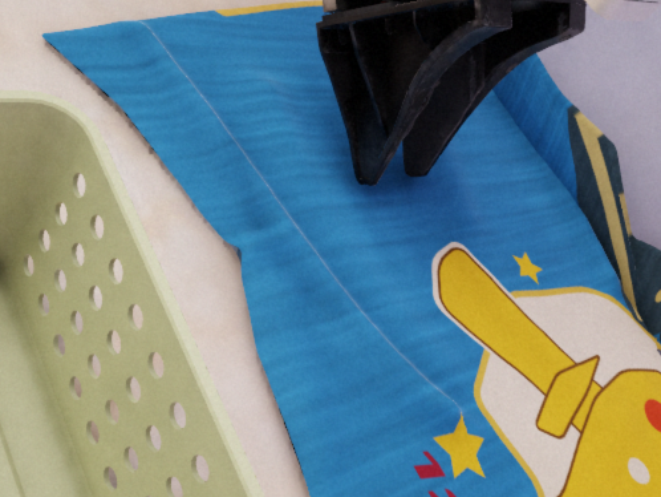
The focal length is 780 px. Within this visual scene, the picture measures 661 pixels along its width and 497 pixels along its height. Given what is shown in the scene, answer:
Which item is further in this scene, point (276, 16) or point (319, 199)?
point (276, 16)

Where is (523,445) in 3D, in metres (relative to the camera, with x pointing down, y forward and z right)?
(0.094, 0.367, 0.092)

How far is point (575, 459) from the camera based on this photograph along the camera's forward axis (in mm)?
381

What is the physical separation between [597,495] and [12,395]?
272 mm

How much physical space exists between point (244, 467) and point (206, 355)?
115 mm

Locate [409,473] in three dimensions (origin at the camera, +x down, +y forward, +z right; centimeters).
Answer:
(9.3, 32.1, 3.3)

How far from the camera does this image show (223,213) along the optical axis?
0.35m

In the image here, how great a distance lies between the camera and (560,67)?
573 millimetres

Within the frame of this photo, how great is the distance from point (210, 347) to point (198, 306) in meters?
0.02

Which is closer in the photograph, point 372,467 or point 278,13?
point 372,467

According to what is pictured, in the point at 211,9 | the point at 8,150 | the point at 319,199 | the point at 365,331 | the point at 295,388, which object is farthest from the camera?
the point at 211,9

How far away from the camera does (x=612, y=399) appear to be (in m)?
0.42

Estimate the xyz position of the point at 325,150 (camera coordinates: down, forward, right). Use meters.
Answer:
(-0.052, 0.414, -0.002)

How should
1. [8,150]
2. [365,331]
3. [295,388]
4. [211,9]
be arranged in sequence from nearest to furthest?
[8,150] < [295,388] < [365,331] < [211,9]

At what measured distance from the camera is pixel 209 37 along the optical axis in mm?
416

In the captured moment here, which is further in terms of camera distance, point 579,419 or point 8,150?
point 579,419

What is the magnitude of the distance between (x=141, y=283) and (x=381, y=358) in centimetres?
15.0

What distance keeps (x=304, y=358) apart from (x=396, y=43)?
0.522ft

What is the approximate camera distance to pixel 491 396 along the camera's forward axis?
374mm

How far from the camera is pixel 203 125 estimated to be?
366 millimetres

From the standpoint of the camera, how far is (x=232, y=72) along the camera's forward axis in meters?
0.41

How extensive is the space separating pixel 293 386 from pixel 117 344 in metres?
0.07

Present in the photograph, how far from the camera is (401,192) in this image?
43.1cm
